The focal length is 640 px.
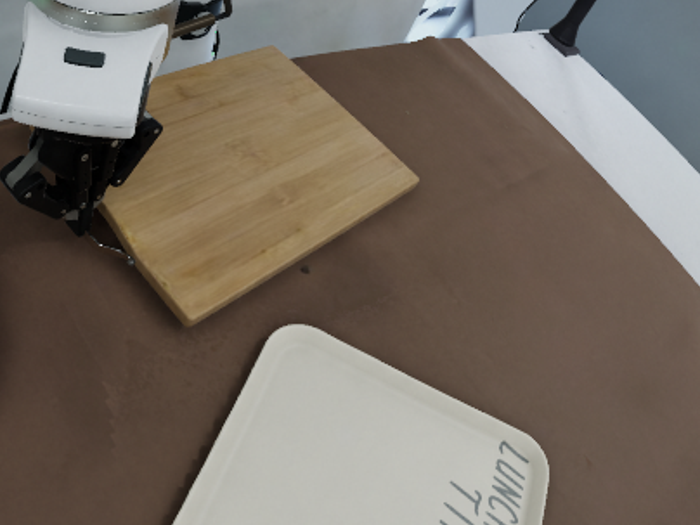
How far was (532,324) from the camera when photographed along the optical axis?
24.83 inches

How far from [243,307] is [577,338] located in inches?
14.06

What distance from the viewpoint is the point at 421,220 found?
0.657m

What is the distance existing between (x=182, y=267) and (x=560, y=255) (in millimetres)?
444

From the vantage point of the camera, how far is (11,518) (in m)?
0.339

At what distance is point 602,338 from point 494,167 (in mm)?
249

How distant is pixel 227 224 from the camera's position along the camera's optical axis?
52.2 cm

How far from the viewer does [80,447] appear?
0.387m

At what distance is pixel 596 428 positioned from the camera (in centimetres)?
58.1

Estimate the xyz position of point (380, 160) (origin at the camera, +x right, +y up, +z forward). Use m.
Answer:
(0.032, 0.105, 0.657)

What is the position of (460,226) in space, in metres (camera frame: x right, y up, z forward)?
(0.118, 0.038, 0.677)

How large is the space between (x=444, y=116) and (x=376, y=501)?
510 millimetres

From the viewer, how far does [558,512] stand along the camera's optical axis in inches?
19.96

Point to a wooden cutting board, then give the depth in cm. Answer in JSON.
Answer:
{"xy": [205, 191], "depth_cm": 53.3}

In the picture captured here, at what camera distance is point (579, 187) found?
82.9 cm

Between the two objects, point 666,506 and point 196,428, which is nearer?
point 196,428

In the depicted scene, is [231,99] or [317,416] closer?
[317,416]

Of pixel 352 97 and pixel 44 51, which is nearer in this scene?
pixel 44 51
